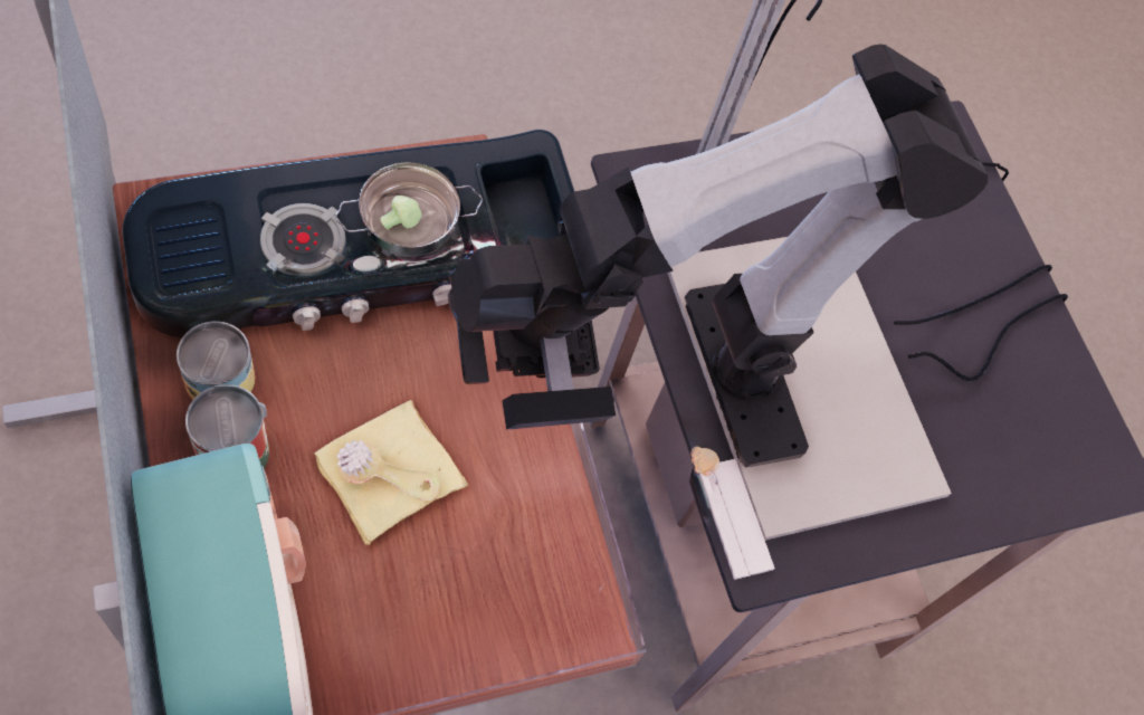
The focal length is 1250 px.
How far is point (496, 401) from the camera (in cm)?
122.6
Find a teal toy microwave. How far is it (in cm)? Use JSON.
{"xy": [213, 583], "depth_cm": 95.4}
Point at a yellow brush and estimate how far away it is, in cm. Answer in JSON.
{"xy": [358, 465], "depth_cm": 113.5}
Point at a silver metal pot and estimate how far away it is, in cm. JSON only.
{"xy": [408, 175], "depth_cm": 125.3}
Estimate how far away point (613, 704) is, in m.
1.822
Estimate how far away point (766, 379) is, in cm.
121.2
